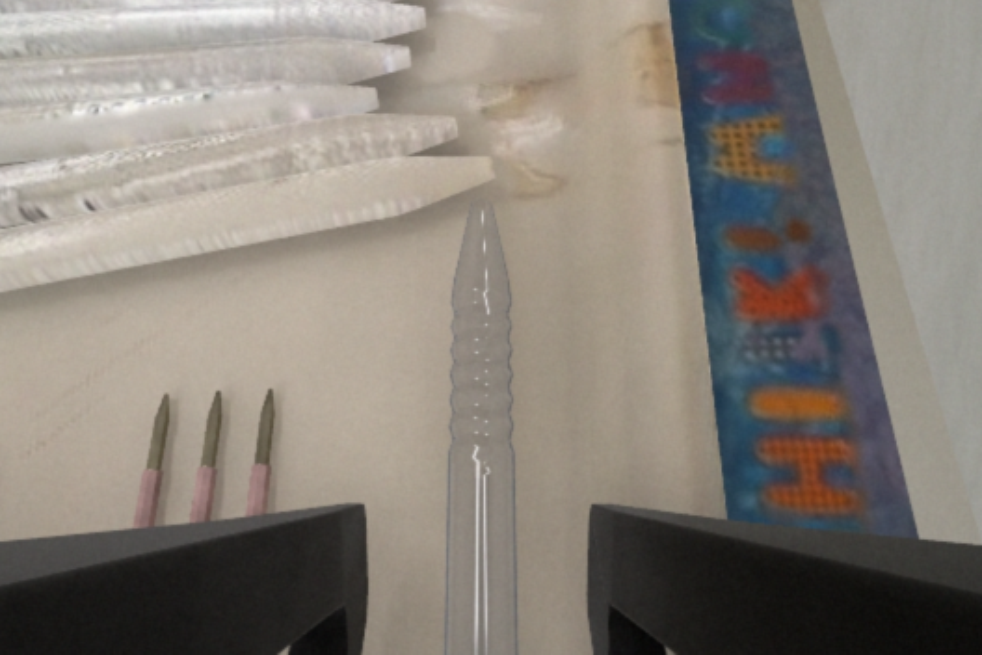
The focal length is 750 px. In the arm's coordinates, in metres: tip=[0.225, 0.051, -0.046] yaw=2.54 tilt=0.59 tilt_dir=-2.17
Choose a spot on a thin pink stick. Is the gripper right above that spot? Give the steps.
Thin pink stick: pixel (266, 425)
Spot straight below the gripper: (477, 558)
Error right in the image ≈ -0.032 m
Error up in the image ≈ 0.020 m
Image right, in the arm's axes = (cos(yaw), sin(yaw)) = (cos(2.54), sin(2.54)) = (-0.824, 0.566)
Image up, in the arm's axes = (-sin(yaw), cos(yaw)) = (-0.566, -0.824)
Move = error right × image right + error up × image up = -0.032 × (-0.824, 0.566) + 0.020 × (-0.566, -0.824) = (0.015, -0.035) m
Target = tip + move = (0.225, 0.051) + (0.015, -0.035) = (0.240, 0.016) m
Length of the move = √(0.015² + (-0.035)²) = 0.038 m
Lined up (within 0.02 m)? 0.038 ≥ 0.02, so no
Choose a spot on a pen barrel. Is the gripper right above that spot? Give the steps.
Pen barrel: pixel (36, 259)
Spot straight below the gripper: (477, 558)
Error right in the image ≈ -0.069 m
Error up in the image ≈ 0.046 m
Image right, in the arm's axes = (cos(yaw), sin(yaw)) = (cos(2.54), sin(2.54)) = (-0.824, 0.566)
Image up, in the arm's axes = (-sin(yaw), cos(yaw)) = (-0.566, -0.824)
Move = error right × image right + error up × image up = -0.069 × (-0.824, 0.566) + 0.046 × (-0.566, -0.824) = (0.031, -0.077) m
Target = tip + move = (0.225, 0.051) + (0.031, -0.077) = (0.256, -0.026) m
Length of the move = √(0.031² + (-0.077)²) = 0.083 m
Lined up (within 0.02 m)? 0.083 ≥ 0.02, so no
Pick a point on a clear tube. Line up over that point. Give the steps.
Clear tube: pixel (488, 330)
Spot straight below the gripper: (477, 558)
Error right in the image ≈ 0.002 m
Error up in the image ≈ 0.033 m
Image right, in the arm's axes = (cos(yaw), sin(yaw)) = (cos(2.54), sin(2.54)) = (-0.824, 0.566)
Image up, in the arm's axes = (-sin(yaw), cos(yaw)) = (-0.566, -0.824)
Move = error right × image right + error up × image up = 0.002 × (-0.824, 0.566) + 0.033 × (-0.566, -0.824) = (-0.020, -0.026) m
Target = tip + move = (0.225, 0.051) + (-0.020, -0.026) = (0.205, 0.025) m
Length of the move = √((-0.020)² + (-0.026)²) = 0.033 m
Lined up to begin with (within 0.02 m)? 0.033 ≥ 0.02, so no
